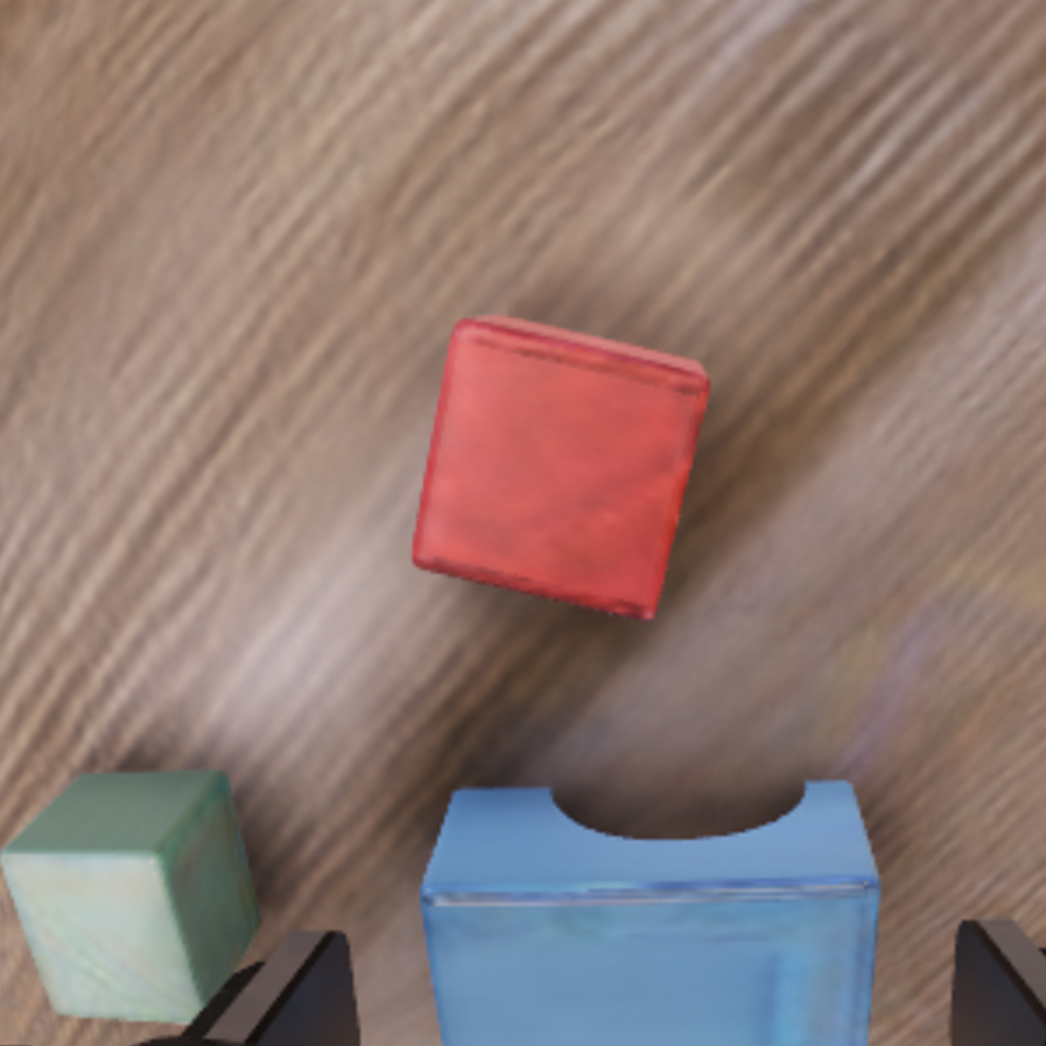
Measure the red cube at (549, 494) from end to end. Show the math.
True size ≈ 3.0 cm
Edge pixels: (526, 594), (586, 336)
Size in pixels = √((586 - 526)² + (594 - 336)²) = 265 px
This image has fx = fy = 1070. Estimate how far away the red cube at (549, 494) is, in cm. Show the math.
Depth = focal length × true size / size in pixels = 1070 × 3.0 / 265 = 12.1 cm
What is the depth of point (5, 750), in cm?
15.9
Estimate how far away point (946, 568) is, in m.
0.153
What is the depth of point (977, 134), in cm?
13.2
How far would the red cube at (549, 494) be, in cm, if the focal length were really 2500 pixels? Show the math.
Depth = focal length × true size / size in pixels = 2500 × 3.0 / 265 = 28.3 cm
